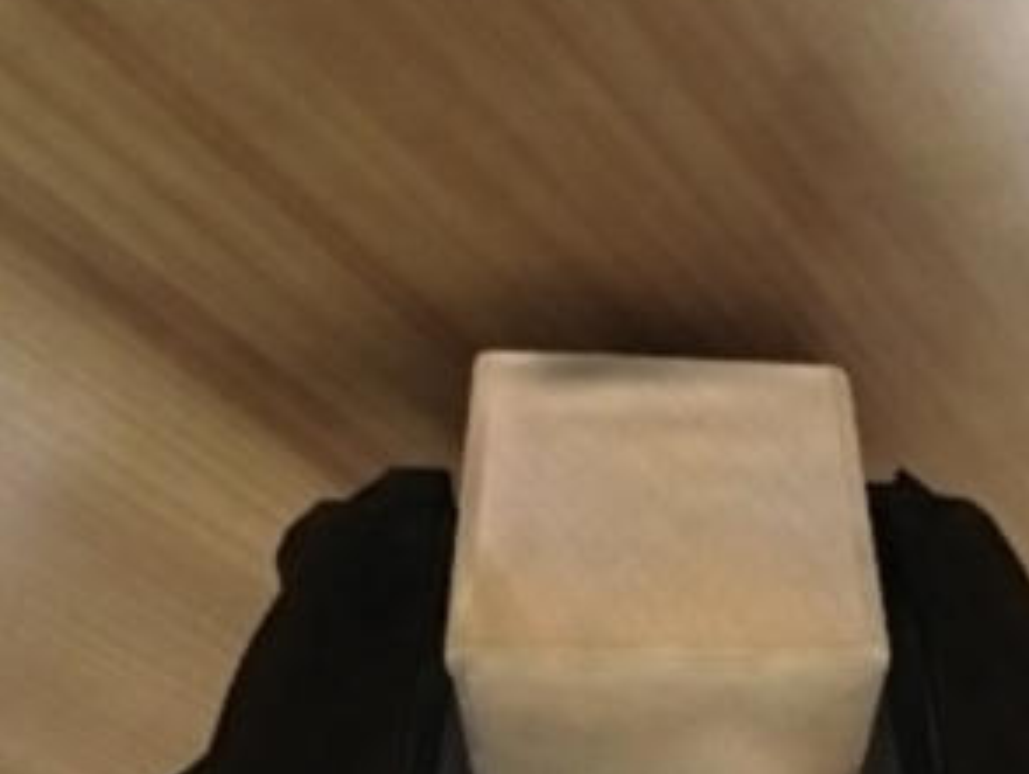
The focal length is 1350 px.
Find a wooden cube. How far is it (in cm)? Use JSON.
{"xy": [698, 607], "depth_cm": 9.4}
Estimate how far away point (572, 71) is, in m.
0.103
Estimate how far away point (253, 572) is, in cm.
15.0
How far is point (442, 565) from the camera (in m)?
0.102
